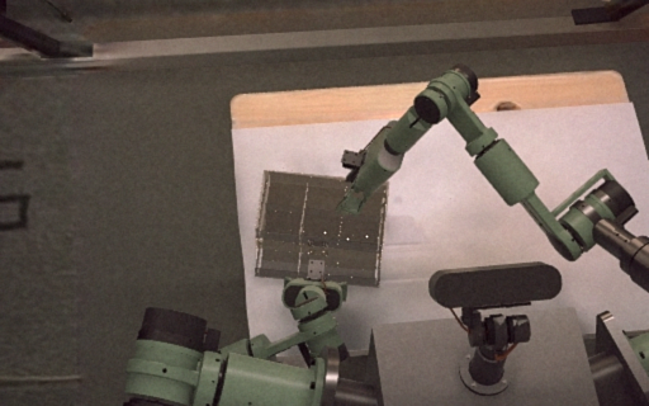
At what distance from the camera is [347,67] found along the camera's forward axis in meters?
3.51

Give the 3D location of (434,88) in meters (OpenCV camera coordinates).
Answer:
(0.173, -0.181, 2.109)

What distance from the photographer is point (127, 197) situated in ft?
10.72

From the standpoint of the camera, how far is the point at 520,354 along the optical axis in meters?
1.72

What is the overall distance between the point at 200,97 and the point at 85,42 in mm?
327

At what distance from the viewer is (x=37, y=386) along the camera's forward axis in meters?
2.99

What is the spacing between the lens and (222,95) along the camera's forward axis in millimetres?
3446

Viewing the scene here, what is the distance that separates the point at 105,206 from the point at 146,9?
2.069 ft

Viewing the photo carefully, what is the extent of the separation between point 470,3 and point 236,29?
0.64 metres

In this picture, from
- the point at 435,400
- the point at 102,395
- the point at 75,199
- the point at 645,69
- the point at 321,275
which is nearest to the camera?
the point at 435,400

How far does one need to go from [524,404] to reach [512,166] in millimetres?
524

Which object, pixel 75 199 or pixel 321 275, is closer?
pixel 321 275

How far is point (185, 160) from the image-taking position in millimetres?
3333

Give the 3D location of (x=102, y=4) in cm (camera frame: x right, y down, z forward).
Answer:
(-59.9, -53.4, 359.9)

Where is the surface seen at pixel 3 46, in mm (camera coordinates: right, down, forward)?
(-844, -411, 3510)

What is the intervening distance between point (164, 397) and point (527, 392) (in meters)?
0.46

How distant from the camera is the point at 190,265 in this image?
10.402ft

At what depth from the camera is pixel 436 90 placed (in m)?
2.10

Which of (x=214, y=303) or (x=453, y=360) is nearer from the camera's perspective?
(x=453, y=360)

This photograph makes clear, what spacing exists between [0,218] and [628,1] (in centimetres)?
168.0

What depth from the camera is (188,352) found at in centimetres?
173.0

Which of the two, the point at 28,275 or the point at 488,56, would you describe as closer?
the point at 28,275

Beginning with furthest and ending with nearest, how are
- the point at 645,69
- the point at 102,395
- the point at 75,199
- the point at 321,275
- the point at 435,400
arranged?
the point at 645,69 → the point at 75,199 → the point at 102,395 → the point at 321,275 → the point at 435,400
